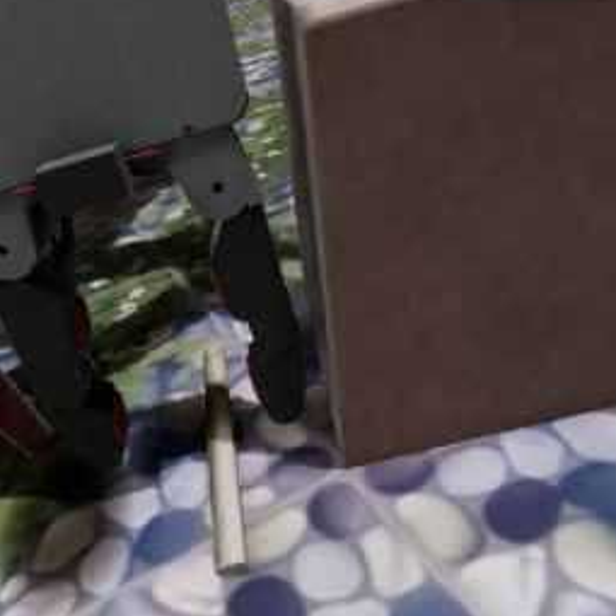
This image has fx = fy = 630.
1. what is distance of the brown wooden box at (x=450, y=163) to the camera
Looks like 12.2 inches.
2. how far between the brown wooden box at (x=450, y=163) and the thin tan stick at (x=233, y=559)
It comes to 9.4 inches.
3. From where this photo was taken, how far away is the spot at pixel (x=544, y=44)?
Its depth is about 11.5 inches.
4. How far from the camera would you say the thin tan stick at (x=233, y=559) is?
The depth is 13.4 inches.
